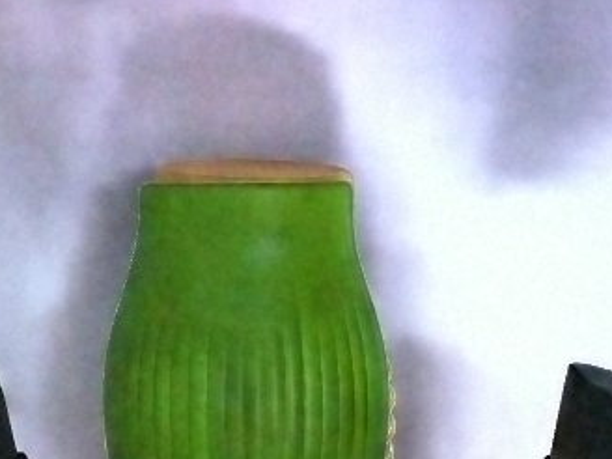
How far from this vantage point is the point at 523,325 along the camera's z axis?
0.18 meters

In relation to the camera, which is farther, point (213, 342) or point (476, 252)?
point (476, 252)

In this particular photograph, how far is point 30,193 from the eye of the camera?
0.18 m

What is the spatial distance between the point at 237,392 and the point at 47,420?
53mm

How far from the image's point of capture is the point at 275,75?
0.562ft

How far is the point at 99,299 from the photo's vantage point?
18.1 centimetres

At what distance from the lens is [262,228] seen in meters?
0.15

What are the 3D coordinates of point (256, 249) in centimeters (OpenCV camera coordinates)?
(-0.6, 0.2, 14.8)

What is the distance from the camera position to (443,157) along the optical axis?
0.573 ft

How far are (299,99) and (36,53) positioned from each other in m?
0.04

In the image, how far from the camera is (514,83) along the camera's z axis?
0.562 ft

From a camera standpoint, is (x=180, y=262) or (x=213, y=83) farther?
(x=213, y=83)

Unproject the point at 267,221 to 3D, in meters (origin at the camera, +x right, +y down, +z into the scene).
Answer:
(-0.005, -0.001, 0.148)

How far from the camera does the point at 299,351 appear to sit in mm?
147

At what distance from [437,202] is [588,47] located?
0.100 feet

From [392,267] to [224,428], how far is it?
45 mm
